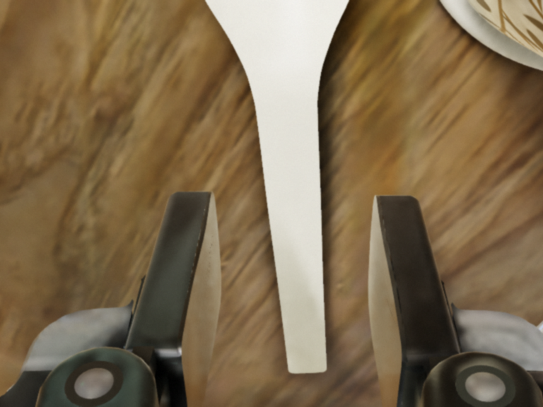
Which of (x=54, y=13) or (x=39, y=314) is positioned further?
(x=39, y=314)

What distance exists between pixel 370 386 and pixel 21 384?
0.13m

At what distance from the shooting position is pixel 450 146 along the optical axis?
0.15m

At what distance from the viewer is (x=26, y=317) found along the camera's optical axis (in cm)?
18.7

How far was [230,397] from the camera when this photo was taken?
203mm

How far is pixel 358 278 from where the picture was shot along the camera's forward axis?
177 millimetres

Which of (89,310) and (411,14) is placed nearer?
(89,310)

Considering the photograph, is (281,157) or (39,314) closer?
(281,157)

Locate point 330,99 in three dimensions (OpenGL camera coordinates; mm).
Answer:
(12, 22, -149)

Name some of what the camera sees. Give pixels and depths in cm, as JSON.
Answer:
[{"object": "spoon", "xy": [264, 36], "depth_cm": 13.2}]

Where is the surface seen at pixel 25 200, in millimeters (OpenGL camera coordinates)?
(-57, 1, -166)

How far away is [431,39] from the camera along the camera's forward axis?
14.0 centimetres

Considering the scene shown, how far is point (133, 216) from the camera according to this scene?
0.17 m

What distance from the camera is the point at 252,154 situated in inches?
6.17

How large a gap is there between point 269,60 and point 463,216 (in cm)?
6.3

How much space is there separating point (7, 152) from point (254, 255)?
61 millimetres

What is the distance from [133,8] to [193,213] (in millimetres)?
54

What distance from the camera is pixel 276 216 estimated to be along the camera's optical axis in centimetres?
15.5
